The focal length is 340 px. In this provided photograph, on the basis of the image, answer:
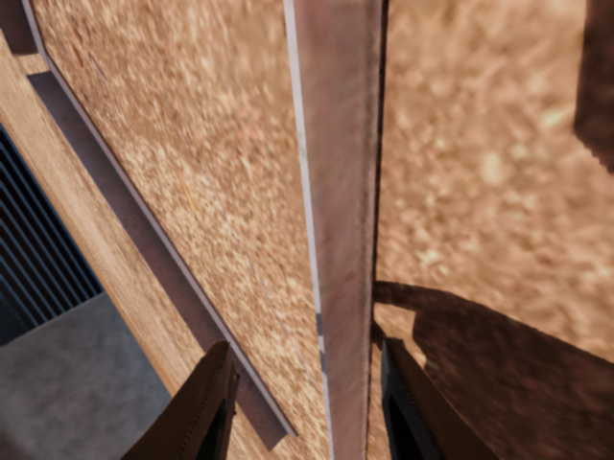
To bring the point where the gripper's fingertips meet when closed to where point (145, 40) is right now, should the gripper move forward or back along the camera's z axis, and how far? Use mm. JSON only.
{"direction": "forward", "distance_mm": 55}

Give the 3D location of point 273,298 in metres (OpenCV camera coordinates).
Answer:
(-0.018, 0.037, 0.186)

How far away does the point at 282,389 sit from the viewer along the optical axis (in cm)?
26.0

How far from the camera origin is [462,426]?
6.5 centimetres

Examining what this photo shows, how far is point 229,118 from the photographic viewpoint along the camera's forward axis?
5.21 inches

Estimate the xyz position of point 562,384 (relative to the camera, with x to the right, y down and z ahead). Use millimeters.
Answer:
(59, 36, 79)

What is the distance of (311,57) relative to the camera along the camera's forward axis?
0.060 meters

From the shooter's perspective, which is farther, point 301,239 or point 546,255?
point 301,239

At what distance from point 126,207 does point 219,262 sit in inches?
5.61

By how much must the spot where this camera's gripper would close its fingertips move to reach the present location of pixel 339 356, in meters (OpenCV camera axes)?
(0.011, 0.007, 0.017)

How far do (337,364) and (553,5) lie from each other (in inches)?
4.23

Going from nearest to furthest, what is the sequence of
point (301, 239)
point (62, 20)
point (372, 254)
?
point (372, 254) < point (301, 239) < point (62, 20)

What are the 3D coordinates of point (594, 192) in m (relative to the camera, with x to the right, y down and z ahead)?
(0.048, -0.006, 0.057)

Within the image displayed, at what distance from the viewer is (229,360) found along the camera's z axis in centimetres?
9.4

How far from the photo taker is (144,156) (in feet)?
0.794

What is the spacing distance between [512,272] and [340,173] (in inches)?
1.72

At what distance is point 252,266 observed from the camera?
0.187 meters

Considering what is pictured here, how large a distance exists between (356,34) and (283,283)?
122 millimetres

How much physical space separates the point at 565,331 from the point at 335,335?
0.195ft

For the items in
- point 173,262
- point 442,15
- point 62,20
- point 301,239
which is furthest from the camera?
point 173,262

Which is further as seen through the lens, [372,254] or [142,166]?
[142,166]

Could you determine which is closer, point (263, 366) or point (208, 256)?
point (208, 256)

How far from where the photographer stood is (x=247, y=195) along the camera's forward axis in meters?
0.152

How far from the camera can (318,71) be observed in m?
0.062

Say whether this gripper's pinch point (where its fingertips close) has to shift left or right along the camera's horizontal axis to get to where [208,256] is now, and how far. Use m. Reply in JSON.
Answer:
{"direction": "left", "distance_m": 0.069}

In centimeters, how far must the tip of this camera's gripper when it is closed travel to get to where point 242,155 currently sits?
8.1
